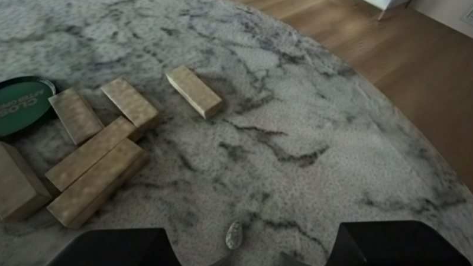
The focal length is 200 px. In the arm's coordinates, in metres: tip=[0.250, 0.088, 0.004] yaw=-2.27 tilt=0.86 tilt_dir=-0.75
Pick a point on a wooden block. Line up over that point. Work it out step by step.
Wooden block: pixel (103, 179)
Where the gripper would land: (255, 257)
Error right in the picture ≈ -0.127 m
Error up in the picture ≈ 0.058 m
Picture right, in the arm's axes = (cos(yaw), sin(yaw)) = (cos(-2.27), sin(-2.27)) = (-0.644, -0.765)
Picture up, in the arm's axes = (-sin(yaw), cos(yaw)) = (0.765, -0.644)
Move = error right × picture right + error up × picture up = -0.127 × (-0.644, -0.765) + 0.058 × (0.765, -0.644) = (0.126, 0.060) m
Target = tip + move = (0.250, 0.088) + (0.126, 0.060) = (0.376, 0.148) m
Length of the move = √(0.126² + 0.060²) = 0.140 m
Lined up before moving (within 0.02 m)? 0.140 ≥ 0.02, so no
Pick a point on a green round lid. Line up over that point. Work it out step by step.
Green round lid: pixel (30, 108)
Where the gripper would land: (255, 257)
Error right in the picture ≈ -0.238 m
Error up in the picture ≈ 0.140 m
Picture right, in the arm's axes = (cos(yaw), sin(yaw)) = (cos(-2.27), sin(-2.27)) = (-0.644, -0.765)
Picture up, in the arm's axes = (-sin(yaw), cos(yaw)) = (0.765, -0.644)
Move = error right × picture right + error up × picture up = -0.238 × (-0.644, -0.765) + 0.140 × (0.765, -0.644) = (0.260, 0.092) m
Target = tip + move = (0.250, 0.088) + (0.260, 0.092) = (0.510, 0.180) m
Length of the move = √(0.260² + 0.092²) = 0.276 m
Lined up before moving (within 0.02 m)? 0.276 ≥ 0.02, so no
